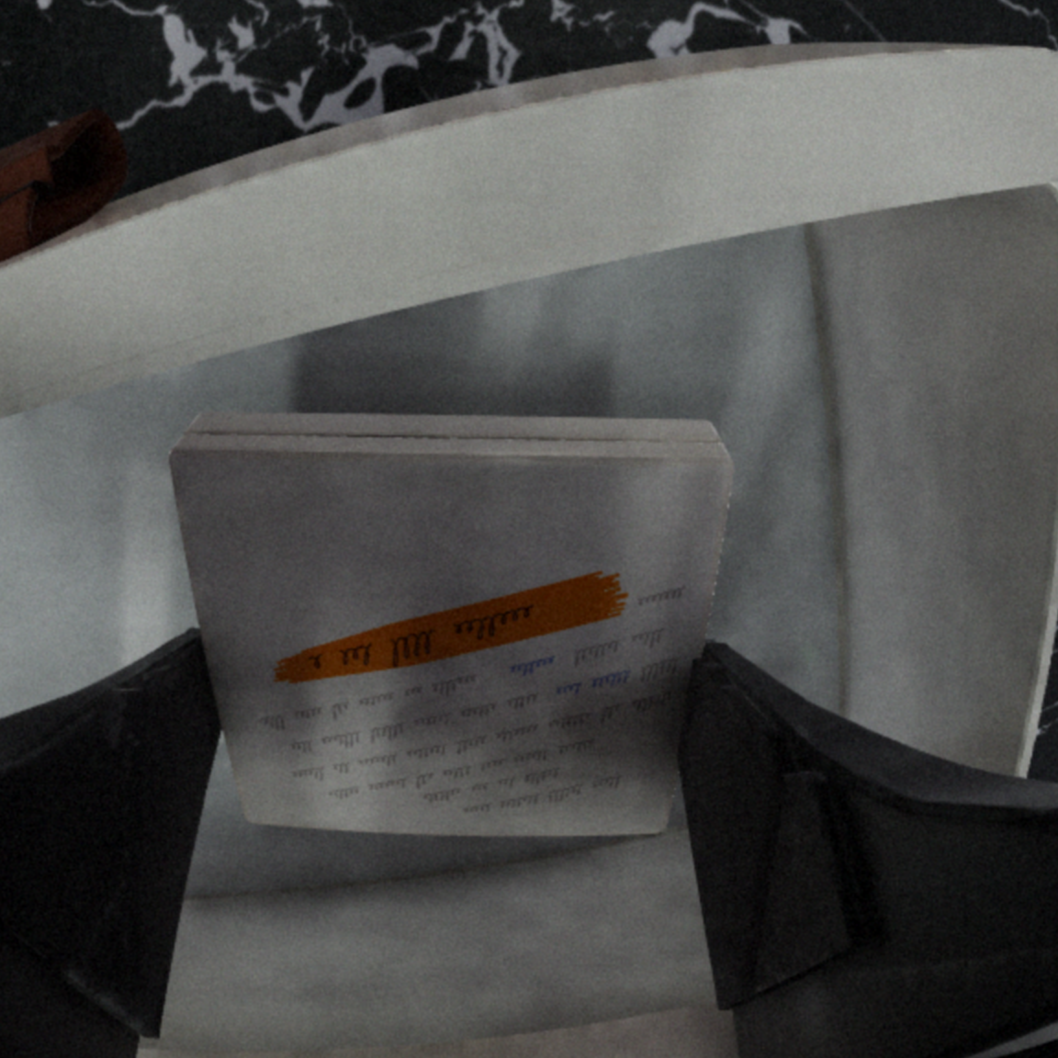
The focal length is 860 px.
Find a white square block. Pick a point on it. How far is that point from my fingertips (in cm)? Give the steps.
Where the fingertips would meet: at (451, 629), depth ~ 13.6 cm
White square block: at (344, 680), depth ~ 12.8 cm
Forward = object depth - fingertip depth = 12.8 - 13.6 = -0.8 cm
Right of the fingertips ~ -1.6 cm
Down from the fingertips ~ 0.7 cm
Straight-line distance = sqrt(forward**2 + right**2 + down**2) = sqrt((-0.8)**2 + (-1.6)**2 + 0.7**2) = 1.9 cm
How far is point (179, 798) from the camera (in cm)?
11.5
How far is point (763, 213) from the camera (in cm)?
7.3
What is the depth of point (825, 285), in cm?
14.3
